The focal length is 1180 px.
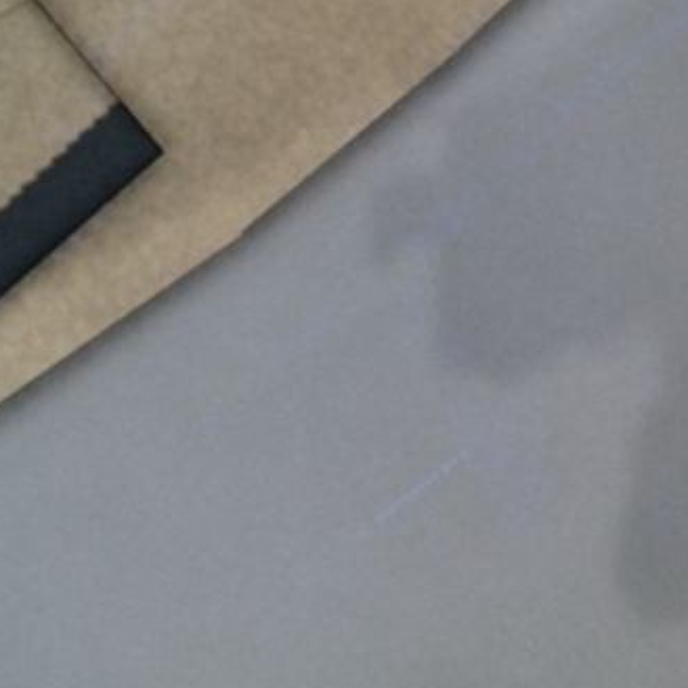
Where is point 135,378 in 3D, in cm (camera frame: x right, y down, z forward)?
(-5.4, 0.9, 31.1)

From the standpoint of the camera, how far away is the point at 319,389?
0.311 m

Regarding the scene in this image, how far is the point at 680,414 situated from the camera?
31.2cm

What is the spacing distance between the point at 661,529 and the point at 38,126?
0.191 m

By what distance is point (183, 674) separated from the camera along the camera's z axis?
0.995 ft

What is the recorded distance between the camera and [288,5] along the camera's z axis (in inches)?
12.30

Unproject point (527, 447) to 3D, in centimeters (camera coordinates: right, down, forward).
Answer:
(4.9, 2.8, 31.0)

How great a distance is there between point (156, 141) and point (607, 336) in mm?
128

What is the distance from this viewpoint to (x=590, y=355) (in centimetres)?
31.3

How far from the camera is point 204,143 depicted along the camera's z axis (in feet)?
1.011

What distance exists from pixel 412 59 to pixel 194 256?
7.7 cm

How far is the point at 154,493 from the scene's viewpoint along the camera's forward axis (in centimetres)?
30.8

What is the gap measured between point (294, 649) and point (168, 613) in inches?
1.31

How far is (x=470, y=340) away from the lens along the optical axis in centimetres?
31.3

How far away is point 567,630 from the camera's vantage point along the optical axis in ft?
1.003

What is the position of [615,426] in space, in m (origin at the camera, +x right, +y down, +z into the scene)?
(0.073, 0.022, 0.311)
